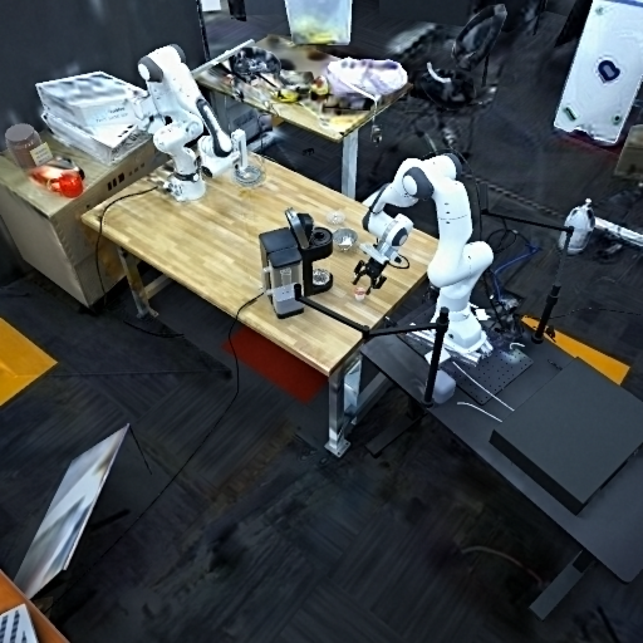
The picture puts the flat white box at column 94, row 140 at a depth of 3.25 m.
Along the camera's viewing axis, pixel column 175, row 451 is 3.07 m out.
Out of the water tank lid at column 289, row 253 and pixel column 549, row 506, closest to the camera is pixel column 549, row 506.
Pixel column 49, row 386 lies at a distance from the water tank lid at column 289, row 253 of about 1.69 m.
